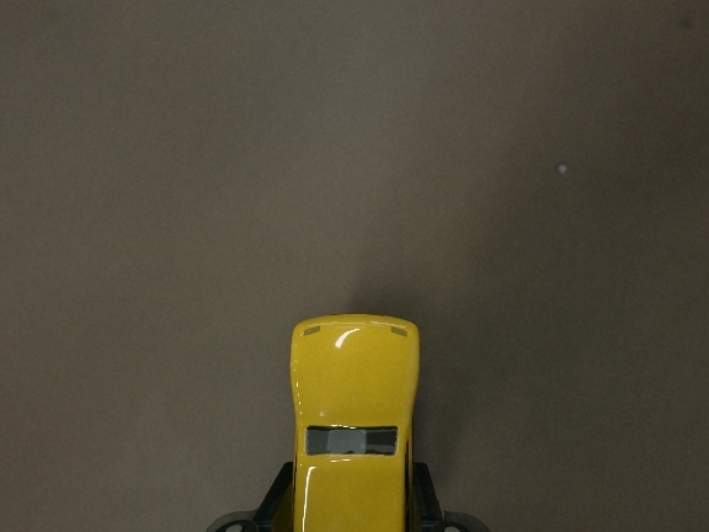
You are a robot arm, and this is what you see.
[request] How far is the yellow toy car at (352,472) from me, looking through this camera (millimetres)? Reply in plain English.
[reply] The distance from the camera to the yellow toy car at (352,472) is 90 mm.
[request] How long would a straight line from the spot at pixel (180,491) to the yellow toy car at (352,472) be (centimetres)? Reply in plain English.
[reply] The distance separating the spot at pixel (180,491) and the yellow toy car at (352,472) is roughly 12.4 cm.
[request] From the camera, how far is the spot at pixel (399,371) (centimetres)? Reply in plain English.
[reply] Measured from the camera, the spot at pixel (399,371) is 10.5 cm away.
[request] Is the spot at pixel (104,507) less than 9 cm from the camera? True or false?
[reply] False.
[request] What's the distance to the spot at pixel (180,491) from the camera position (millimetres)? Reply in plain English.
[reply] The estimated depth of the spot at pixel (180,491) from the camera is 163 mm.
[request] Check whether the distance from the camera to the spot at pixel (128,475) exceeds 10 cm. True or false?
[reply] True.
